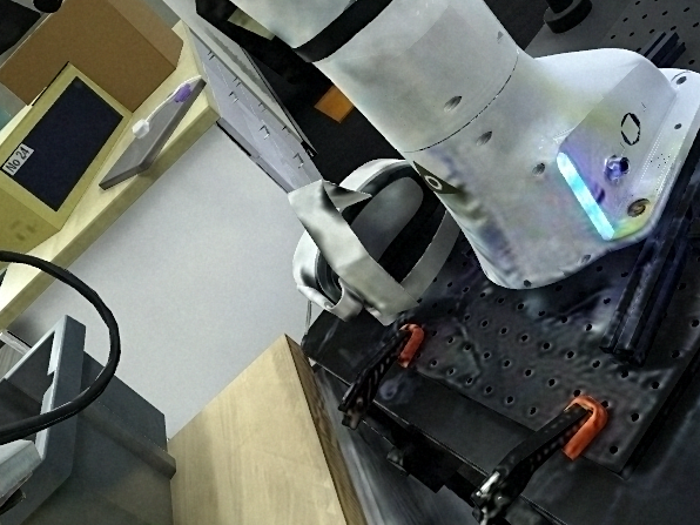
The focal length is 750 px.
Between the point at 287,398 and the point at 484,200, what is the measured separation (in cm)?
33.7

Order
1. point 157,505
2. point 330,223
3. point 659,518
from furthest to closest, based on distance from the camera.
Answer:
point 157,505 → point 330,223 → point 659,518

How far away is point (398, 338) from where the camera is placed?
0.69 m

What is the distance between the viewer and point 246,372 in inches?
33.56

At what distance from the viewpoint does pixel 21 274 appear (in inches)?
79.48

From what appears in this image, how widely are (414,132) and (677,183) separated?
0.21 meters

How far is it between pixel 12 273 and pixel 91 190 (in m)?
0.33

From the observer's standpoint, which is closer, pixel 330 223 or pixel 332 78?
pixel 332 78

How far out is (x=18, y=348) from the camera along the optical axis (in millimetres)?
1995

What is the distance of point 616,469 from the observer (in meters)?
0.47

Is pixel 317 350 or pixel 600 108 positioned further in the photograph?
pixel 317 350

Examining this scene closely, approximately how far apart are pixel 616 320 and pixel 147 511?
0.48m

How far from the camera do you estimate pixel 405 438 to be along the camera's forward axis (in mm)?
697

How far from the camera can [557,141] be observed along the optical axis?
50.3 cm

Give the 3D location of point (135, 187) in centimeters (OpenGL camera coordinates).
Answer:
(-53.5, 18.8, -185.8)

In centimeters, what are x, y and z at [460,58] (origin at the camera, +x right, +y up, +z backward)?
(7.0, 12.8, -46.9)

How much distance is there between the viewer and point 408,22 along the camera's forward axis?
0.46 metres
